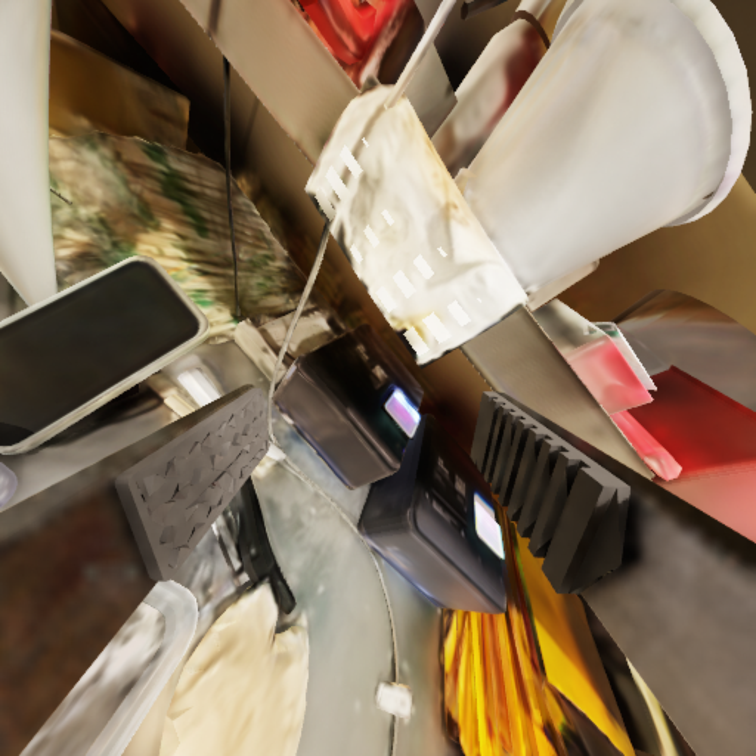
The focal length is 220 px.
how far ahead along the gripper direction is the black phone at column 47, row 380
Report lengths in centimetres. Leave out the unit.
8.0
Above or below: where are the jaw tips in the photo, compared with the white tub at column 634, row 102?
Below
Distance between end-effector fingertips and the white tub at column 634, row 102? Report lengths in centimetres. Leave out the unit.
14.7
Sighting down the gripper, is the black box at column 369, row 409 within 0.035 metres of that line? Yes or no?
No
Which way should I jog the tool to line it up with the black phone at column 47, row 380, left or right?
left
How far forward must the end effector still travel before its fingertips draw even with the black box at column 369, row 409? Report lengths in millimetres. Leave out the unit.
185
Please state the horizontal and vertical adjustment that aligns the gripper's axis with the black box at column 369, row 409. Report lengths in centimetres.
left 0.8 / down 8.5
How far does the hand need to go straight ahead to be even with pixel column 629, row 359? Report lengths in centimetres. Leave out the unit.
2.9
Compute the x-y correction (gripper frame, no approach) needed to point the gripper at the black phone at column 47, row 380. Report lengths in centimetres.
left 22.5 / down 1.2
